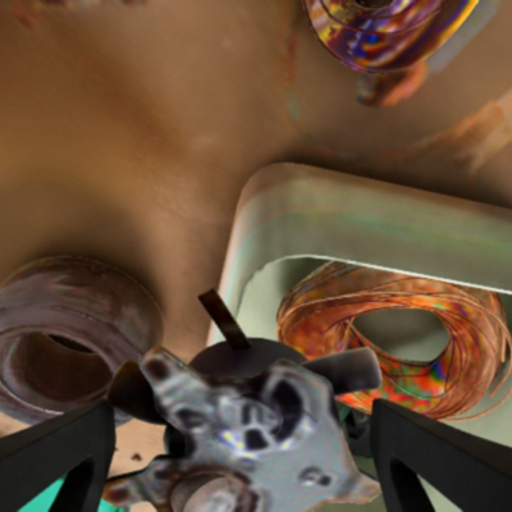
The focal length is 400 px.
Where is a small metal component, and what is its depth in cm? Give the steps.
Pixel: (224, 456)
Endpoints: (106, 400), (335, 400)
Size in the image = 335 - 106 = 229 px
Physical size ≈ 5.5 cm
Distance = focal length · physical size / size in the image = 400 · 5.5 / 229 = 9.6 cm
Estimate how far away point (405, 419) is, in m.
0.084
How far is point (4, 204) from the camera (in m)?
0.175
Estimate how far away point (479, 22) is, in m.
0.137
